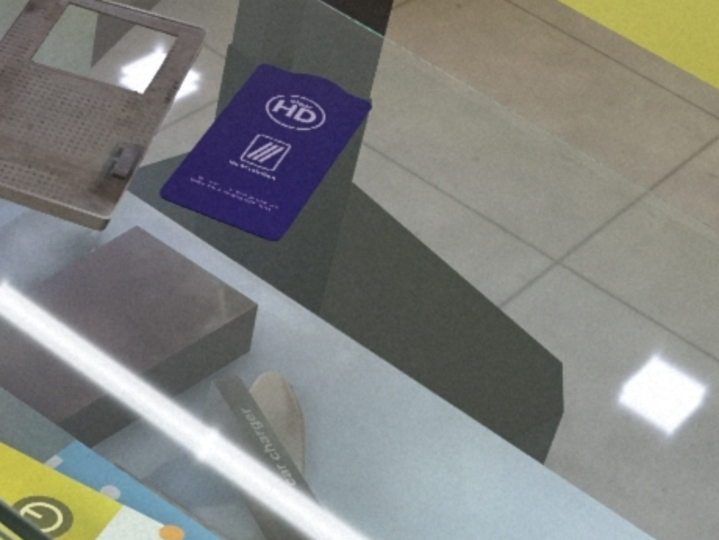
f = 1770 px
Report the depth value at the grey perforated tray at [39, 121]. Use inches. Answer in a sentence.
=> From the viewpoint of this photo, the grey perforated tray at [39, 121] is 38.0 in away.
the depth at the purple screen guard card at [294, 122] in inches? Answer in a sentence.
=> Measured from the camera, the purple screen guard card at [294, 122] is 40.3 in away.
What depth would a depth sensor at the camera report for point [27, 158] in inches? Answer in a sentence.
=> From where the picture was taken, point [27, 158] is about 36.9 in away.
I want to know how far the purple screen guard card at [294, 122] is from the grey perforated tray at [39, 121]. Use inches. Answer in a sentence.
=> The actual distance between the purple screen guard card at [294, 122] and the grey perforated tray at [39, 121] is close to 5.8 in.
